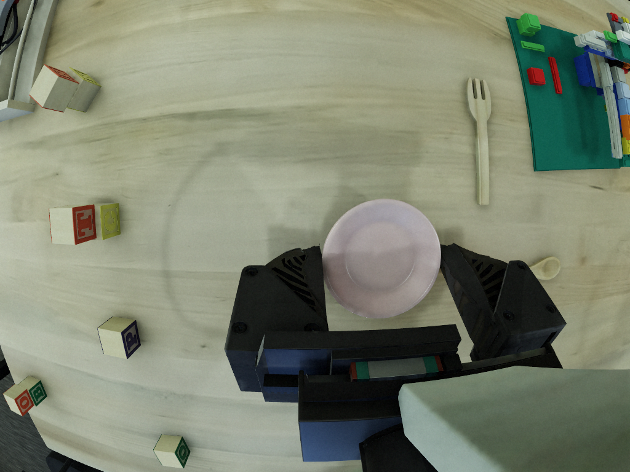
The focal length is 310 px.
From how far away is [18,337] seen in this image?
0.269 meters

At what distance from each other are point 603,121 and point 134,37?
19.68 inches

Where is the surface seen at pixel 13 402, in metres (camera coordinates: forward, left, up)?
(0.224, 0.394, -0.218)

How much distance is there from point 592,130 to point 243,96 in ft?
1.181

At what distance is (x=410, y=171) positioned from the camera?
0.241 metres

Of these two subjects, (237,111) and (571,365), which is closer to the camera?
(237,111)

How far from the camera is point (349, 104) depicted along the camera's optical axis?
232mm

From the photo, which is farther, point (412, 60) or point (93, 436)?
point (93, 436)

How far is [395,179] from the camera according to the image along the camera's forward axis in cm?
24.2

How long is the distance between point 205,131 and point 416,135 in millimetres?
173

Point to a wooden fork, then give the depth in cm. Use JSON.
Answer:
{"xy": [478, 107], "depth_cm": 22.6}

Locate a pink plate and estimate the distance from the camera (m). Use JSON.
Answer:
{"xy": [397, 248], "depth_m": 0.200}

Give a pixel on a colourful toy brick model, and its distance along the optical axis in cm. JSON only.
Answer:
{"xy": [590, 66], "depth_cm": 19.5}

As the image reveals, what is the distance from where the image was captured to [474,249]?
254mm

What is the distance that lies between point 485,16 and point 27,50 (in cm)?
49.1

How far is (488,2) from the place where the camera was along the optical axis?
0.693 feet

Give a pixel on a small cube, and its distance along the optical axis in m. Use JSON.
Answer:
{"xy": [119, 339], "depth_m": 0.234}

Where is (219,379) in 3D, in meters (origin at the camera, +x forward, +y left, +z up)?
(0.274, 0.094, -0.141)

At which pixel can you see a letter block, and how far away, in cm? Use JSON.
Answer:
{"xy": [52, 94], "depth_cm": 17.1}

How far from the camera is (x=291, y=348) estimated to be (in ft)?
0.322

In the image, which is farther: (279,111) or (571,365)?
(571,365)

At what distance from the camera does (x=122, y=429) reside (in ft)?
0.954
